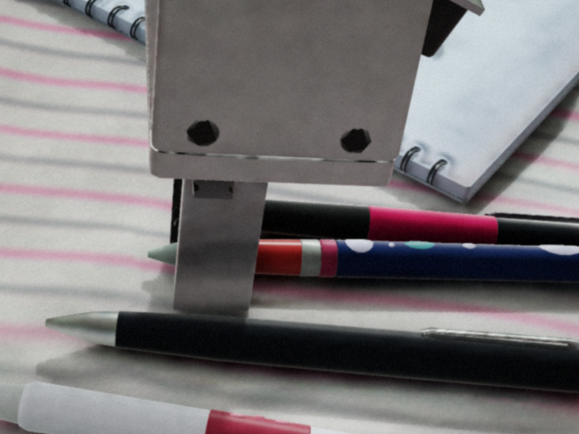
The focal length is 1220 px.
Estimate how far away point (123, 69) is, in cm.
41.0
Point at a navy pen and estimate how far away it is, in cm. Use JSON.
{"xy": [386, 260], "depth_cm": 34.5}
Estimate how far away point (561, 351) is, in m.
0.323
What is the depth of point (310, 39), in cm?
20.0
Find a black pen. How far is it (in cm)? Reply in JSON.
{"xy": [309, 344], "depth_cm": 31.2}
